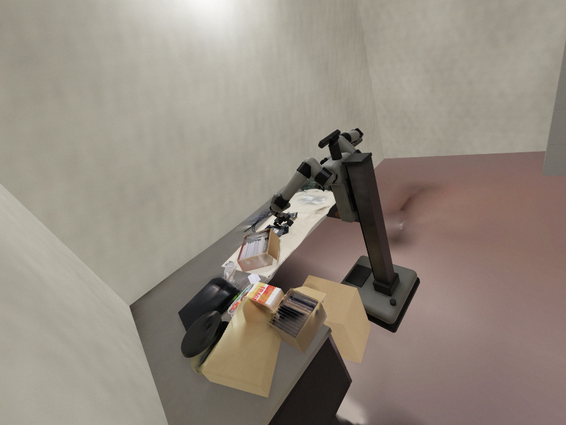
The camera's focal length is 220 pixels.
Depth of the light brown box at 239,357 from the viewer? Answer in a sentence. The light brown box at 239,357 sits about 0.91 m away.
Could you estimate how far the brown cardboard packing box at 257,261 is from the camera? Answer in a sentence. It's about 1.47 m away.
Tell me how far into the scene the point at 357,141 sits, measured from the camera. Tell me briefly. Depth: 1.55 m.
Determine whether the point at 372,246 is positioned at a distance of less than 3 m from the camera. yep
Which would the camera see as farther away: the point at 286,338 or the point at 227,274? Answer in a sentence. It would be the point at 227,274.
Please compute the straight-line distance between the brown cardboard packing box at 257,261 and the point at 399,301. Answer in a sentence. I'd say 1.01 m.
